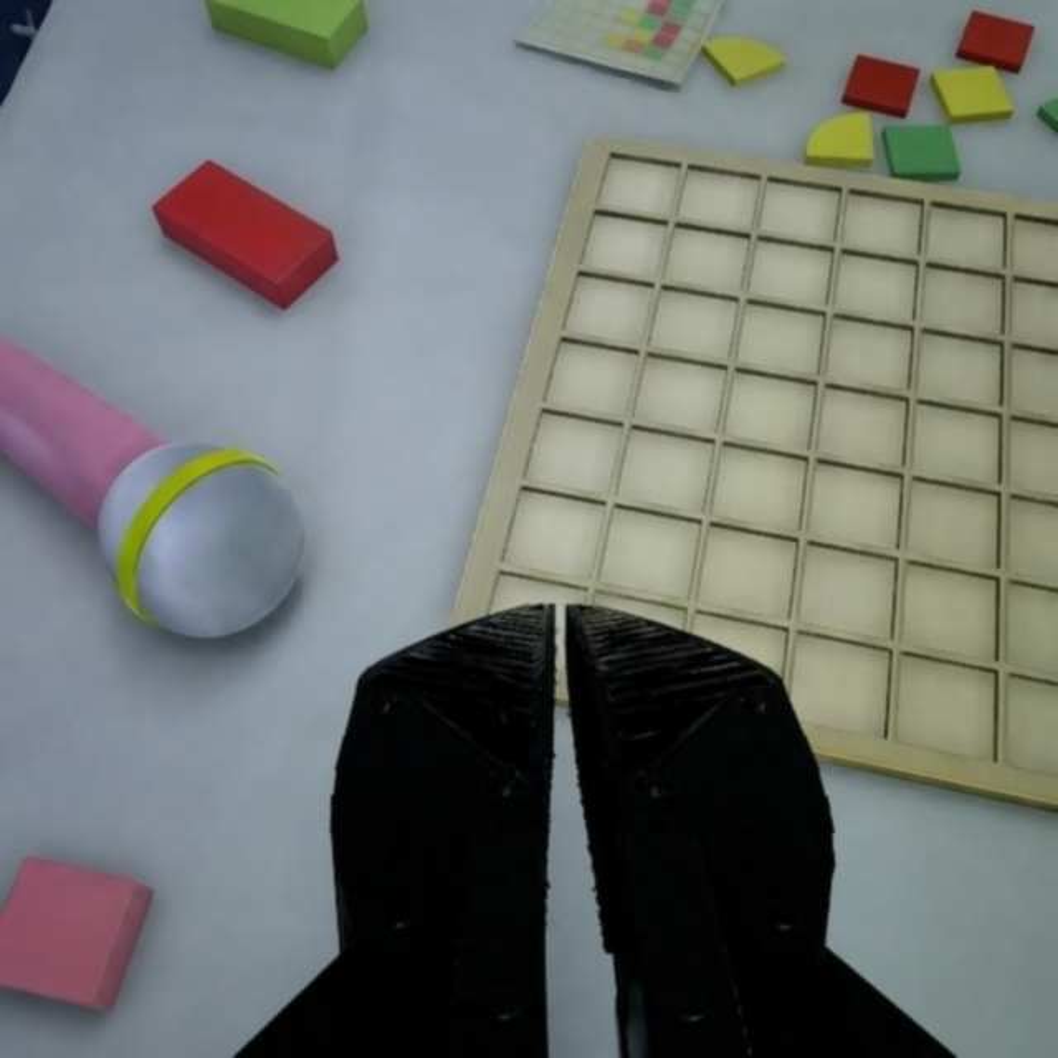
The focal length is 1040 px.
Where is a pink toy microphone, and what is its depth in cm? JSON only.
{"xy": [212, 543], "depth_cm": 26.1}
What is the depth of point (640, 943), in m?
0.095
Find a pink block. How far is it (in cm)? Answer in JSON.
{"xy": [90, 918], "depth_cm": 25.2}
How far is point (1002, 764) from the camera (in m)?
0.275
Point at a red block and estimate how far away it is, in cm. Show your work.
Pixel: (271, 253)
Opposite edges: (173, 187), (318, 277)
Span in pixels = √((318 - 173)² + (277 - 187)²) = 171 px
True span ≈ 6.2 cm
Distance = focal length · true span / span in pixels = 1040 · 6.2 / 171 = 37.7 cm
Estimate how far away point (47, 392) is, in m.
0.300
